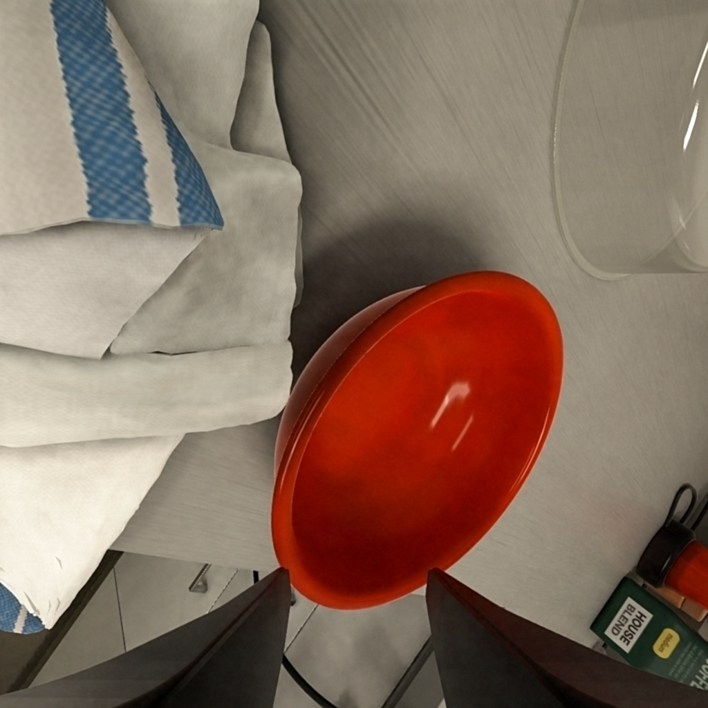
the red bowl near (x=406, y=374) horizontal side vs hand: right
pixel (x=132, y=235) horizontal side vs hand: left
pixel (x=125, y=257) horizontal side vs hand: left
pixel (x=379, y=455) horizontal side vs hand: right
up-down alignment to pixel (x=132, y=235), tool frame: up 8.9 cm
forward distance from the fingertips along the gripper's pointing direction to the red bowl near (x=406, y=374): 13.1 cm
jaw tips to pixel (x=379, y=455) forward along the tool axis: 12.1 cm
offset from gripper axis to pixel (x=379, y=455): right 1.4 cm / down 5.6 cm
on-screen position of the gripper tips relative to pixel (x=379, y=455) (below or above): below
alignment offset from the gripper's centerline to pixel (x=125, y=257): left 4.7 cm / up 8.4 cm
